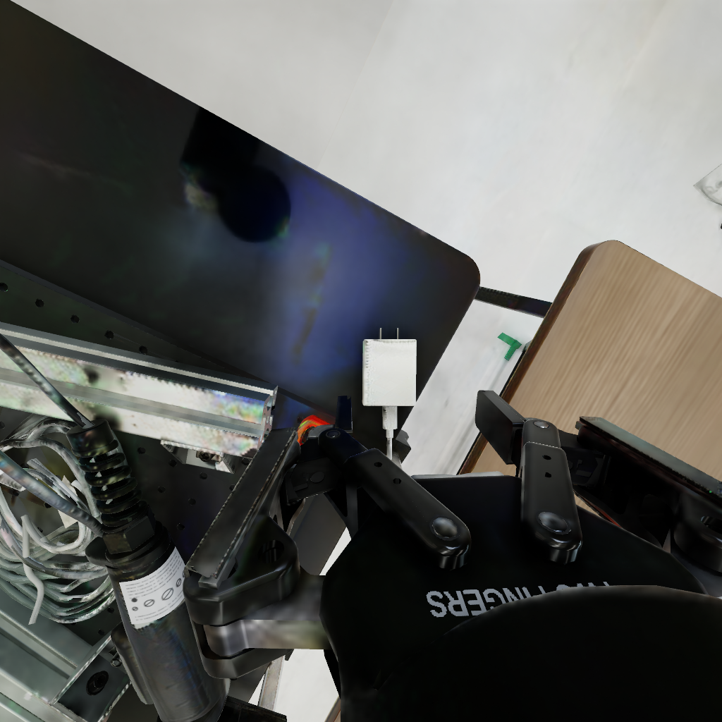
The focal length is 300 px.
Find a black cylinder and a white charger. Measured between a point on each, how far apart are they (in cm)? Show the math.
Black cylinder: pixel (154, 608), depth ≈ 19.5 cm
White charger: pixel (393, 371), depth ≈ 21.3 cm
Offset across the image ≈ 21.8 cm
Depth offset = 21.3 - 19.5 = 1.8 cm
Distance = sqrt(offset across the image^2 + depth offset^2) = sqrt(21.8^2 + 1.8^2) = 21.9 cm
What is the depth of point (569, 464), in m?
0.115
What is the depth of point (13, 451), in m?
0.231
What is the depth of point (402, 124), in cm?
85.2
